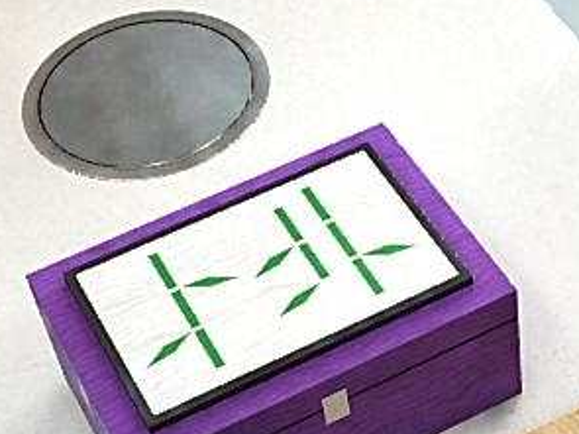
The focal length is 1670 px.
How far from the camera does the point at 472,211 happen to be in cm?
106.0

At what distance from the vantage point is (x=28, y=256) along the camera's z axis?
1084mm

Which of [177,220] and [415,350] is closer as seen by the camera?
[415,350]

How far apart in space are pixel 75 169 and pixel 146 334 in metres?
0.263

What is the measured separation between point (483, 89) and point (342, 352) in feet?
1.057

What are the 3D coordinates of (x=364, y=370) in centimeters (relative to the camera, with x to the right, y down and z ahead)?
(3.9, 8.0, 87.4)

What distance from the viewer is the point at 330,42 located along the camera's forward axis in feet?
3.903

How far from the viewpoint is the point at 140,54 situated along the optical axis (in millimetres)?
1206

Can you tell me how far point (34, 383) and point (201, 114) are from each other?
0.240 m

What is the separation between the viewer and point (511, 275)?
1018mm

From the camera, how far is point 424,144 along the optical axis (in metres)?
1.107

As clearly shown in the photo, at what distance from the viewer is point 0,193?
1127 millimetres

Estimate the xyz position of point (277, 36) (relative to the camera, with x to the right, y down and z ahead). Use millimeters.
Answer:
(-8, -128, 1201)

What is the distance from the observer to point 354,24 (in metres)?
1.200

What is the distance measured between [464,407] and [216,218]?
17.5 cm

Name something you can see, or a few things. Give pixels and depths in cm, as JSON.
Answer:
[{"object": "chest", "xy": [421, 389], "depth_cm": 90.8}, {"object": "white panel", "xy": [183, 340], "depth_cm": 88.8}]
